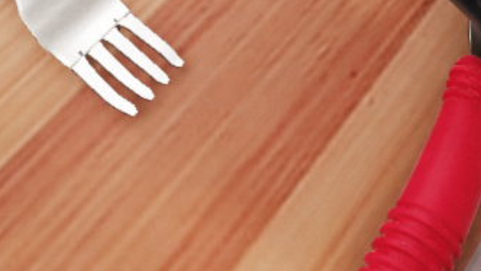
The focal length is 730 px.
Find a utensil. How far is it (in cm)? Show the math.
Location: (410, 234)
Edge pixels: (414, 167), (480, 197)
Span in the image = √((480 - 414)² + (197 - 167)²) = 72 px
Actual span ≈ 2.0 cm
Depth = focal length × actual span / span in the image = 730 × 2.0 / 72 = 20.3 cm
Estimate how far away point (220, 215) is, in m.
0.200
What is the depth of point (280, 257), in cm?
20.0
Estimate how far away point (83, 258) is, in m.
0.187
